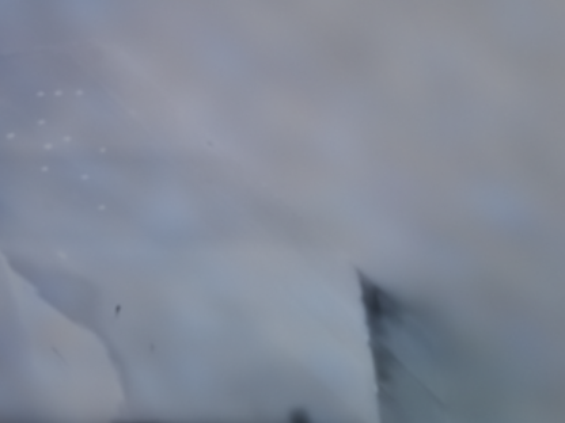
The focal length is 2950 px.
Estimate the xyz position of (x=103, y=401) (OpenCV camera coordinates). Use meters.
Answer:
(-0.148, 0.158, 2.446)

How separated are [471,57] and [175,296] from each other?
0.339 metres

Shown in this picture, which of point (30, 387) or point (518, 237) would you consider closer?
point (518, 237)

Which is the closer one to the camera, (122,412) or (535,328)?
(535,328)

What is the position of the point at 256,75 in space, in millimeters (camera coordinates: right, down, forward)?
(-21, -106, 2286)

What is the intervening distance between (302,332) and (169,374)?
12.8 cm

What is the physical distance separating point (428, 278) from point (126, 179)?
0.258 meters

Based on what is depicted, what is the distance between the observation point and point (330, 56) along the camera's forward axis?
2258mm

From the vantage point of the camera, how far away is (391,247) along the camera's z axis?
90.61 inches

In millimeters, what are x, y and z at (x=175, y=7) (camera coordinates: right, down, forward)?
(-83, -159, 2292)

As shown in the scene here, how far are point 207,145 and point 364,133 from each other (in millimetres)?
133

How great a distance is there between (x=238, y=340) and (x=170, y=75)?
22.8 cm

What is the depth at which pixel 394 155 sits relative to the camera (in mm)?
2266

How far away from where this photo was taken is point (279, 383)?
93.68 inches

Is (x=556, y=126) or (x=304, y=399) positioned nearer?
(x=556, y=126)

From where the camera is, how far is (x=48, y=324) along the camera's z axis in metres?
2.440

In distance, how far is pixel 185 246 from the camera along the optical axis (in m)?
2.367

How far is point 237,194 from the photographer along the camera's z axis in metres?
2.330

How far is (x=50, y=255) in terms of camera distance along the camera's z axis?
241.6 centimetres

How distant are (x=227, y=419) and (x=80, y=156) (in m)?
0.248

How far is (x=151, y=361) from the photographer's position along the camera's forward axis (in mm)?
2416
